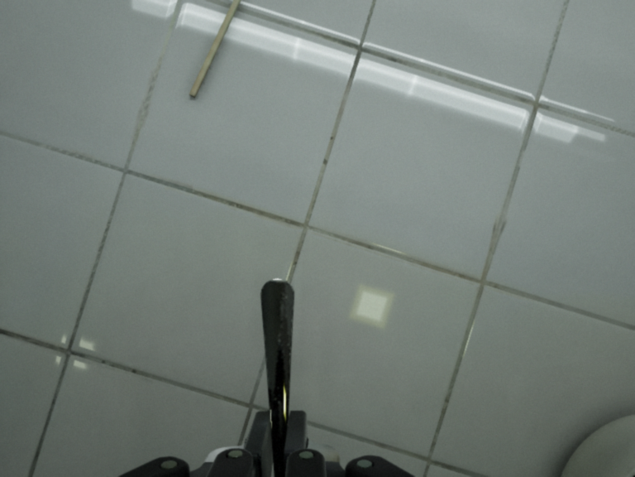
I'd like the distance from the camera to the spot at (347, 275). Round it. ~28 cm
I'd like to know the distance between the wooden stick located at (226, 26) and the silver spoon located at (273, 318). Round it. ~18 cm
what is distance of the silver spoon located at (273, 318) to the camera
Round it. ~19 cm
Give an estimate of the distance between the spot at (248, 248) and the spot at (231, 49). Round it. ~12 cm
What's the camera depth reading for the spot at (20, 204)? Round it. ~28 cm
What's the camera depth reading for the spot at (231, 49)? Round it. ~28 cm
